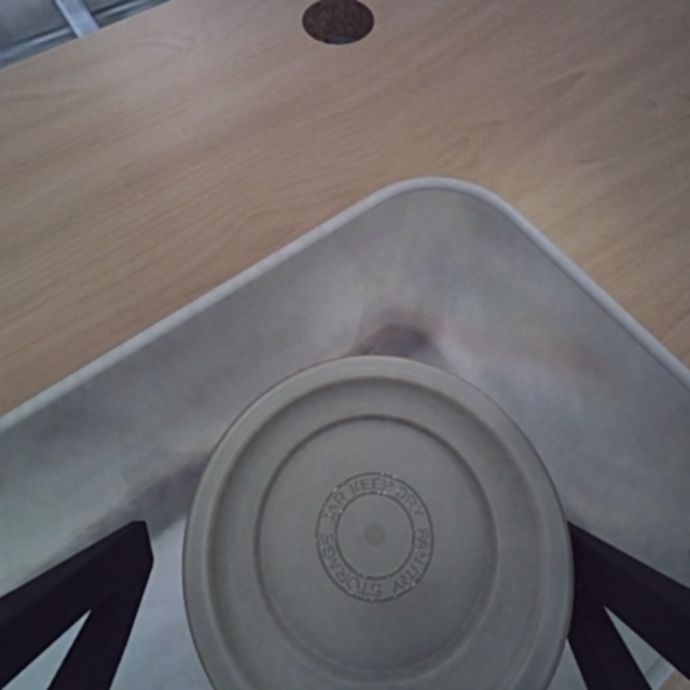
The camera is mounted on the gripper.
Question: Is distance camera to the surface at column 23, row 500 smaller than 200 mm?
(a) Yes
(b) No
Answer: a

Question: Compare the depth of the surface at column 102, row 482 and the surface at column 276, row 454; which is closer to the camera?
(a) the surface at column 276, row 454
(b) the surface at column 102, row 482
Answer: a

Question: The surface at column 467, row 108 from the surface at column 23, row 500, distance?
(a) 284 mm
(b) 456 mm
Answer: a

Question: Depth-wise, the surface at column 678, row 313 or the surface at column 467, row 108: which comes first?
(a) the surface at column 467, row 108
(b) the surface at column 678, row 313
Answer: b

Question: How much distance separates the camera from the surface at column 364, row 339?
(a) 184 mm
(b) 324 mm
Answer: a

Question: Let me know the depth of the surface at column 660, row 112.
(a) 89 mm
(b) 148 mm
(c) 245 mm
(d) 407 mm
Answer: c

